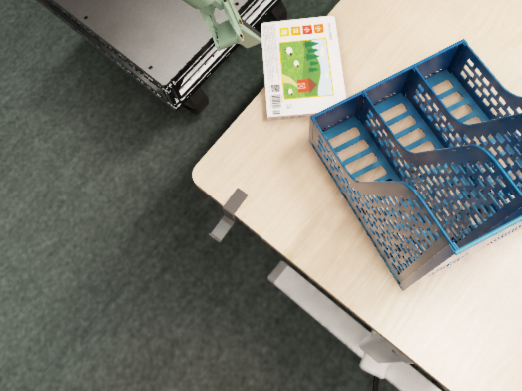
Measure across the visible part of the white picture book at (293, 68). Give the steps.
Physical size: about 12.3 cm
Edges: (264, 71), (341, 64)
Apparent size = sqrt((341 - 264)^2 + (71 - 64)^2) = 77 px
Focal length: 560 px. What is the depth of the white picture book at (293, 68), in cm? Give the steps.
Distance = focal length * physical size / apparent size = 560 * 12.3 / 77 = 89.5 cm
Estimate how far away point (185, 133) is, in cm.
161.5
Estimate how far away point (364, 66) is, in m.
0.91
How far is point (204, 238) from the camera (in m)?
1.48
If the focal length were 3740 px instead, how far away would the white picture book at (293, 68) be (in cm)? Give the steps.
Distance = focal length * physical size / apparent size = 3740 * 12.3 / 77 = 597.4 cm
